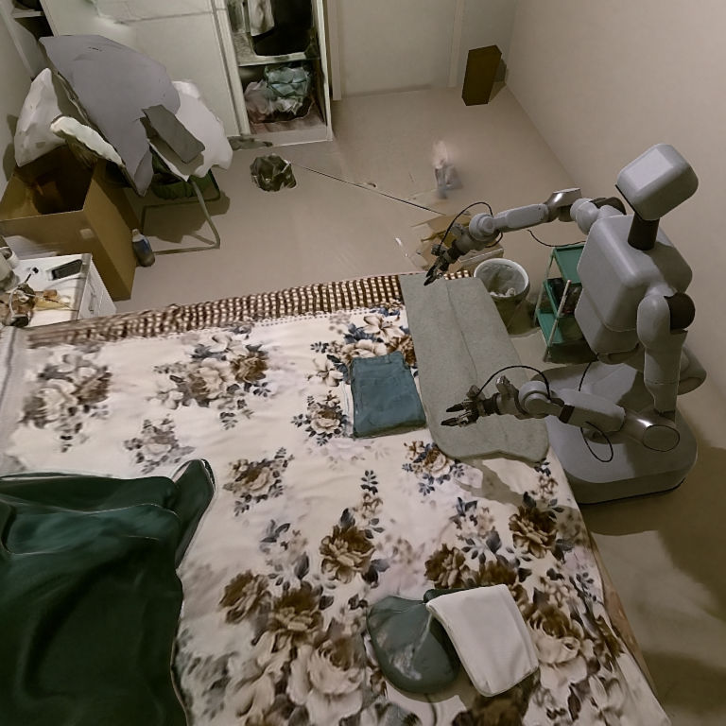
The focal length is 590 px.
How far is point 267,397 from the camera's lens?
216.2 centimetres

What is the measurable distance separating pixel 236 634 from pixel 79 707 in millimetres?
405

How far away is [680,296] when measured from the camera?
1.534m

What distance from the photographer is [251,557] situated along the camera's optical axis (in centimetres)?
177.4

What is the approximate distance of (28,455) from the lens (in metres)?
2.039

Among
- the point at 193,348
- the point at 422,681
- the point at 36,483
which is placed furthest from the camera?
the point at 193,348

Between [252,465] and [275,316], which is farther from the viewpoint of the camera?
[275,316]

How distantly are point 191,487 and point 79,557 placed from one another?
43.6 cm

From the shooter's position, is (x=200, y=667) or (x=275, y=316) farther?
(x=275, y=316)

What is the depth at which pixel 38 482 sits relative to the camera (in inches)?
74.37

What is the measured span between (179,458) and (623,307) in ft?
4.915

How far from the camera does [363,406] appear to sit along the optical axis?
2.063m

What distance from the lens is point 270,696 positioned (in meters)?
1.526

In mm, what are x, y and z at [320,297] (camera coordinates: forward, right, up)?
(2443, -175, 274)

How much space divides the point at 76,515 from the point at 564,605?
4.657 feet

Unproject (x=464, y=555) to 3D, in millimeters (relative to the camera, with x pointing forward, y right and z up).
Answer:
(1757, 304, -576)

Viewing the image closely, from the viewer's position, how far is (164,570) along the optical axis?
1.641 m
